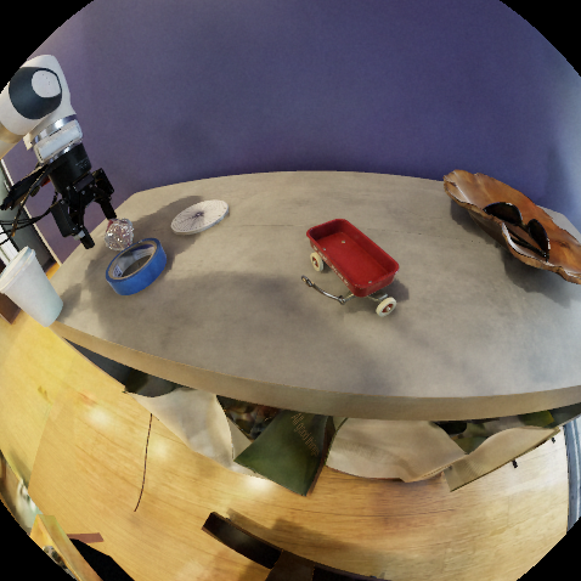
* **closer: the white paper cup at (34, 302) or the spot at pixel (526, 171):** white paper cup at (34, 302)
* **camera range to the white round disc coaster at (189, 223) (metres):** 0.37
* **depth at the red toy cart at (349, 247) (metres):** 0.25
* **Euclidean distance the white round disc coaster at (189, 223) to the spot at pixel (298, 359) (metres):** 0.30
* **larger camera distance the spot at pixel (203, 77) or the spot at pixel (412, 438):** spot at pixel (412, 438)
* **camera-to-spot at pixel (463, 225) distance (metres):** 0.31
* **farther from viewpoint the spot at pixel (445, 106) vs the spot at pixel (83, 447):** spot at pixel (83, 447)
* **the spot at pixel (298, 359) z distance from camera (metres):** 0.20
